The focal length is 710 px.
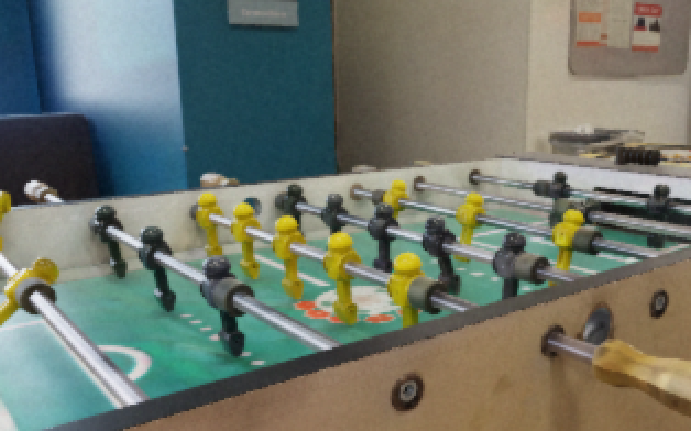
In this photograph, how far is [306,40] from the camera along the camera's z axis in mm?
2250

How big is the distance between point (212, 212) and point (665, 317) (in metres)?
0.67

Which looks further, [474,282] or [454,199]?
[454,199]

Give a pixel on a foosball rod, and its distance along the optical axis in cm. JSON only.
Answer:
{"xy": [408, 286], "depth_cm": 67.6}

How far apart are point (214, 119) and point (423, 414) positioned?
1738mm

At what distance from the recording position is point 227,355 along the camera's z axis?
0.74 metres

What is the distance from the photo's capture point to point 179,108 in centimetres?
206.4

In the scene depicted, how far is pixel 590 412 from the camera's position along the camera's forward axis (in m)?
0.60

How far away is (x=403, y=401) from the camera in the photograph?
47.3 centimetres

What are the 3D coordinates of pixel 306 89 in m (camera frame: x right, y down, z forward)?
(-0.119, -0.400, 2.274)

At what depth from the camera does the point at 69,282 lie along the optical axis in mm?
1029

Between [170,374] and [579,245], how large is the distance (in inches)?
19.93

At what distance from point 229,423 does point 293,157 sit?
1.91 m

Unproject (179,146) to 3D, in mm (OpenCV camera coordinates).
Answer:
(-479, -199, 2102)

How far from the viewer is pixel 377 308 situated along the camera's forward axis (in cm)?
87.2

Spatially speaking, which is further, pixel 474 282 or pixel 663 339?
pixel 474 282

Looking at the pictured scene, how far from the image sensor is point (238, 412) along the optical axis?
39.7 cm
